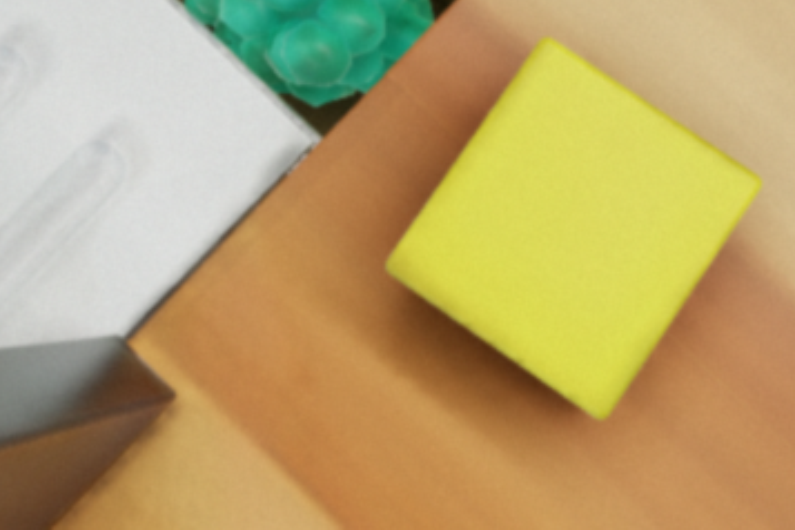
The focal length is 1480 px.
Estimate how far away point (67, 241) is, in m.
0.190
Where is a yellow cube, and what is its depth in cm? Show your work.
Location: (542, 197)
Opposite edges: (492, 345), (656, 107)
Size in pixels = √((656 − 492)² + (345 − 107)²) = 289 px
Physical size ≈ 3.1 cm
Distance from the camera = focal length × physical size ÷ size in pixels = 1480 × 3.1 ÷ 289 = 15.9 cm
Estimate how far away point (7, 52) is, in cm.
19.5
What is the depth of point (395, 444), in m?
0.184
